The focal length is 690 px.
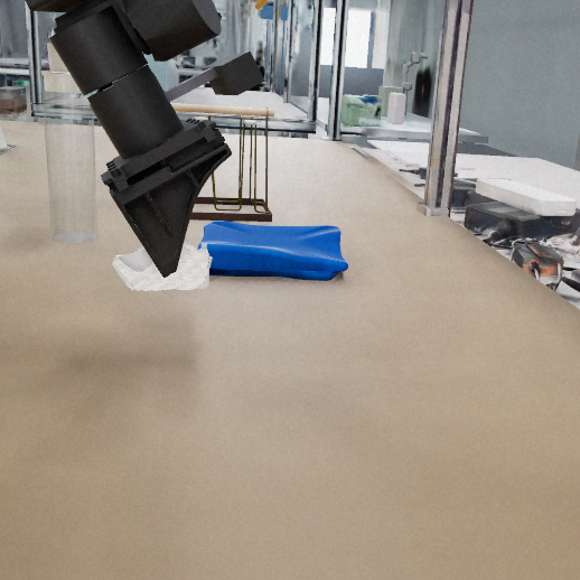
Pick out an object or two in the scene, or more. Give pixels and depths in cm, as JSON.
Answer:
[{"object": "wire cup rack", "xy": [228, 110], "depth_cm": 112.7}, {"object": "clear bottle", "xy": [77, 221], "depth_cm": 91.8}, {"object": "white crumpled tissue", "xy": [140, 263], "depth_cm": 59.3}, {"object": "white box", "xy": [518, 197], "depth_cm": 122.4}, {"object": "blue folded cloth", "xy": [248, 255], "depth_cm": 82.4}]

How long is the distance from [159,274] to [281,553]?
0.948 ft

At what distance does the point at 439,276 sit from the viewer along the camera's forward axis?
891 mm

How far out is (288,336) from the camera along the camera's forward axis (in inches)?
26.31

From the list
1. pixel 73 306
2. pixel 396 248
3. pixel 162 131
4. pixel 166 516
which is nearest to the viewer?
pixel 166 516

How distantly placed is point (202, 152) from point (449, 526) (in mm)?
339

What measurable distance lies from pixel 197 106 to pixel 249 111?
8.3 cm

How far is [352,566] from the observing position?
0.367m

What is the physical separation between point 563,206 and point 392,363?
0.722 metres

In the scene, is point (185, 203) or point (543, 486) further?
point (185, 203)

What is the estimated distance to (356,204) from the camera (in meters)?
1.325

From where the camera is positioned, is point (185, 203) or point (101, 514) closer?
point (101, 514)

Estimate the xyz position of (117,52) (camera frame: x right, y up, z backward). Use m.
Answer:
(-0.129, 0.179, -0.524)

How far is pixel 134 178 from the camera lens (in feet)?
1.912

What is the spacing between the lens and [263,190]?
1.399m

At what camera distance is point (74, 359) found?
597 millimetres

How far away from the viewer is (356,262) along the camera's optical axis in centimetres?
93.1

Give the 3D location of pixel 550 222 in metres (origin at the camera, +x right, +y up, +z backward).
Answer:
(0.469, 0.122, -1.203)
